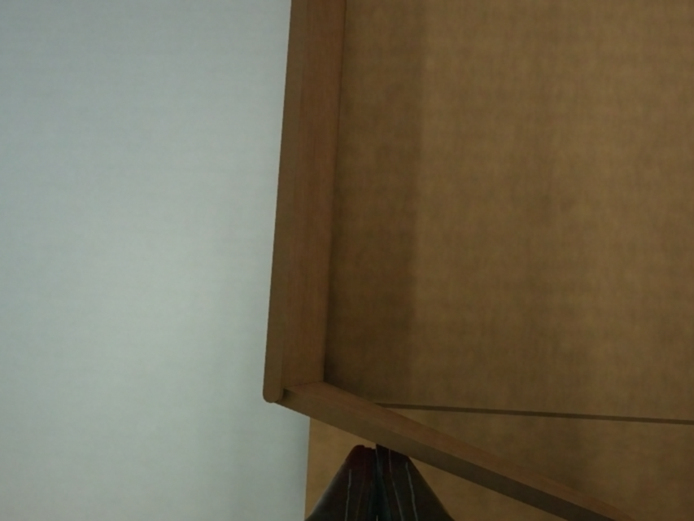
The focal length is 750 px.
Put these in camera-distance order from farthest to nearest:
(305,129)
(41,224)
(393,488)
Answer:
(41,224) → (305,129) → (393,488)

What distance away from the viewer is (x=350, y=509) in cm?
8.7

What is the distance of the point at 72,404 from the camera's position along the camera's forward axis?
0.578ft

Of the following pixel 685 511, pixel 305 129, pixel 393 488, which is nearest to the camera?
pixel 393 488

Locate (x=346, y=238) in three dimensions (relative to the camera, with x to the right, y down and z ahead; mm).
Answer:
(0, -5, 172)

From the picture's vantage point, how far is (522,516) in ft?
0.533

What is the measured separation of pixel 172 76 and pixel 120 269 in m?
0.049

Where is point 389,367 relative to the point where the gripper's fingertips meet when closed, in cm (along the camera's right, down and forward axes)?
(0.5, -0.4, 4.8)

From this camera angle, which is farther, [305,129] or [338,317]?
[338,317]

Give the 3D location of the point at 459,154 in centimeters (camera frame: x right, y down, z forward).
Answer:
(2.6, -2.5, 17.3)

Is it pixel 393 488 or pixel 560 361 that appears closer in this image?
pixel 393 488

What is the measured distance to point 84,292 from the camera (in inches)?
7.06

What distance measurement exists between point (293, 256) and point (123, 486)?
9.0 cm

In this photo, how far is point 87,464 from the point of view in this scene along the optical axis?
0.174 m

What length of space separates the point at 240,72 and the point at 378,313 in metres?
0.069

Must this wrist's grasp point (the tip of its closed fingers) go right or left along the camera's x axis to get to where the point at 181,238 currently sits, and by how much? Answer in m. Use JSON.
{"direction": "left", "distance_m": 0.044}

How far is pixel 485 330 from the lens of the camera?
0.167 m

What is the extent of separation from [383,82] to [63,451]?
114 mm

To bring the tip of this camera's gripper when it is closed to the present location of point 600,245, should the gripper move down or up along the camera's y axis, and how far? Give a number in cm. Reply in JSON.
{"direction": "up", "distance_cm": 3.1}

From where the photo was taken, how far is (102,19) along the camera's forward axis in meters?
0.188

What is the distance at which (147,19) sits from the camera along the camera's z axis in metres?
0.187

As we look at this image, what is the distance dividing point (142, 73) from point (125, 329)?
0.206 ft

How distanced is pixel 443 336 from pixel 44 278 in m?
0.095

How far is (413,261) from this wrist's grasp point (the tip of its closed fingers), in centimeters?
5.9

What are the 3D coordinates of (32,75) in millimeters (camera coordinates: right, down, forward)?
(-77, -46, 187)

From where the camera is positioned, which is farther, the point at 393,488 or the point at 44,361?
the point at 44,361

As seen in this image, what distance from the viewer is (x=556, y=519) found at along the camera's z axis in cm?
16.2
